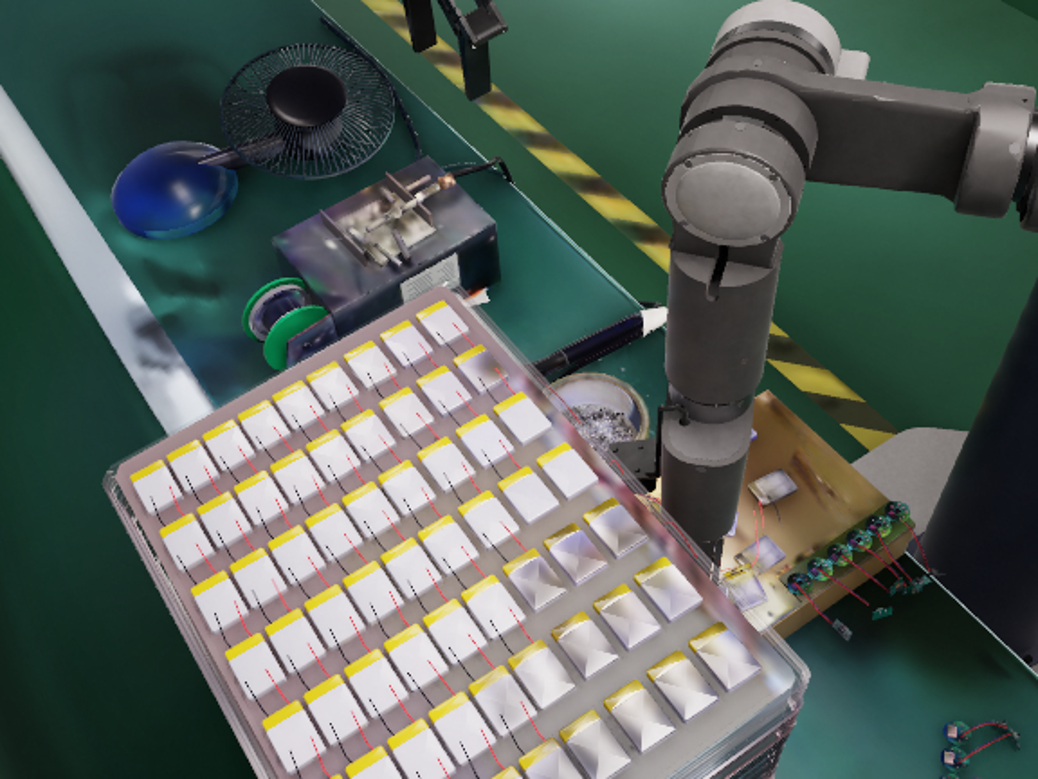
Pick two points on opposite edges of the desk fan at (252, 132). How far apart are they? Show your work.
True span: about 28.6 cm
Edge pixels: (111, 190), (385, 79)
Span in pixels = sqrt((385 - 111)^2 + (190 - 79)^2) = 296 px
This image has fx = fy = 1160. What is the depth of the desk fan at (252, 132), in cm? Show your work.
Depth = focal length * true span / span in pixels = 1160 * 28.6 / 296 = 112.1 cm
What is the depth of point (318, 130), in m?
1.117
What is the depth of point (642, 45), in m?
2.358
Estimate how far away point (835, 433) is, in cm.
175.5
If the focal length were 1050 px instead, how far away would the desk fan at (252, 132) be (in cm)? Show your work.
Depth = focal length * true span / span in pixels = 1050 * 28.6 / 296 = 101.5 cm
